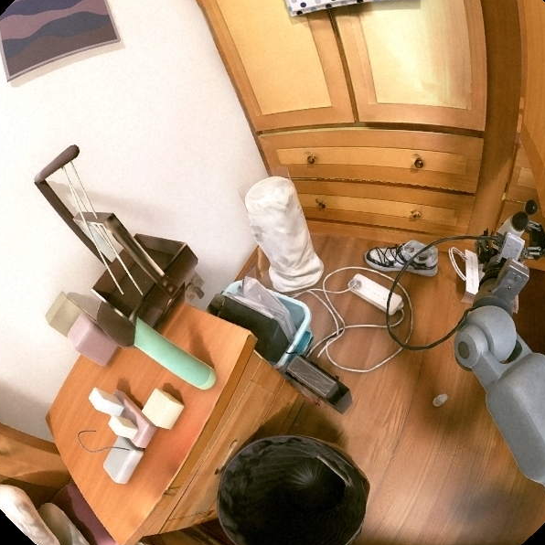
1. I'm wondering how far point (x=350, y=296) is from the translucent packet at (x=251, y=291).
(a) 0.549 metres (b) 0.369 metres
b
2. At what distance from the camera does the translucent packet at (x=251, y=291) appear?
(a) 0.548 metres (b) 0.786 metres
b
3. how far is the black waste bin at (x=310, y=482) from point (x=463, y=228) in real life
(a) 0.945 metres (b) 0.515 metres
a
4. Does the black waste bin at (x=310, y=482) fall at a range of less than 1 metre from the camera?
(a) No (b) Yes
b
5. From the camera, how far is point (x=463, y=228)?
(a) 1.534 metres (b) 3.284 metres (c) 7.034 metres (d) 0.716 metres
d
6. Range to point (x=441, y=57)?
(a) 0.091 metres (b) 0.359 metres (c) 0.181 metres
b
